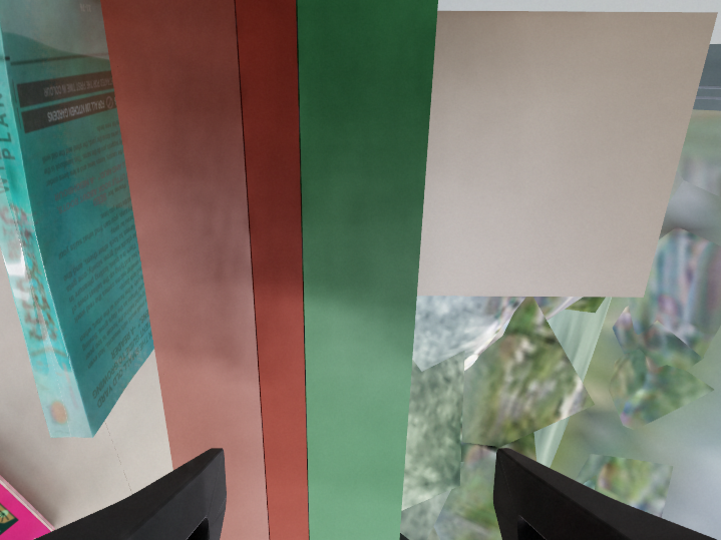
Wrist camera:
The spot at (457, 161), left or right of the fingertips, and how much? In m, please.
right 0.061
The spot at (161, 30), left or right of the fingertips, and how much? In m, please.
left 0.041
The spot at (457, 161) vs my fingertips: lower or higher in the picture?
higher
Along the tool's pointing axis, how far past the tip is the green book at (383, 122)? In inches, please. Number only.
0.6
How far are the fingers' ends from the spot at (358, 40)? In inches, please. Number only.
3.7
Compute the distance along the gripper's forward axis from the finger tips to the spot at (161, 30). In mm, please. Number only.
12
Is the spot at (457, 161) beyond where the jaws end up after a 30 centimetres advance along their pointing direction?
no
